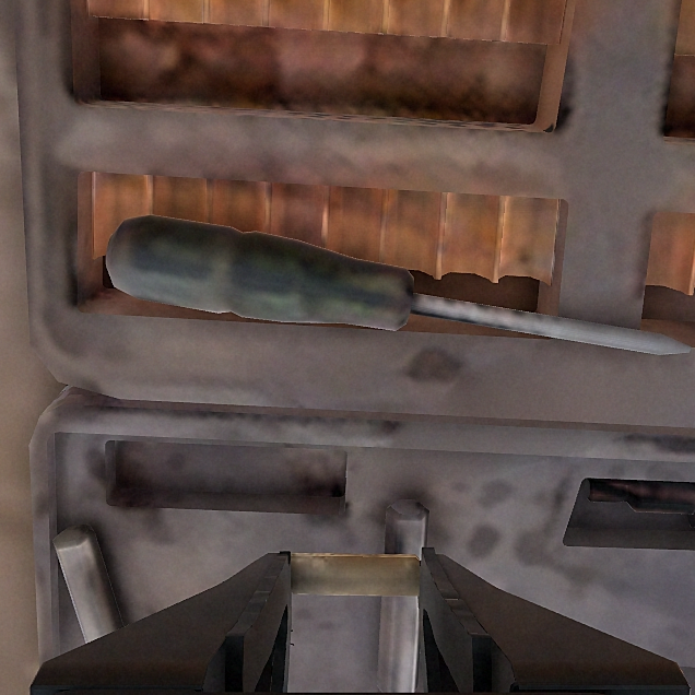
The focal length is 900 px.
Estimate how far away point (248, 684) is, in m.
0.124
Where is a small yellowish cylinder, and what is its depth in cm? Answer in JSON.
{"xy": [340, 568], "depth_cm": 18.3}
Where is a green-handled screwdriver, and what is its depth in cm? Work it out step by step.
Location: (186, 273)
Edges: (106, 250), (690, 347)
Size in the image = √((690 − 106)² + (347 − 250)²) = 592 px
Physical size ≈ 13.4 cm
Distance from the camera = focal length × physical size / size in the image = 900 × 13.4 / 592 = 20.4 cm
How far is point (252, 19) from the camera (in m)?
0.210
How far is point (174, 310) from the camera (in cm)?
21.7
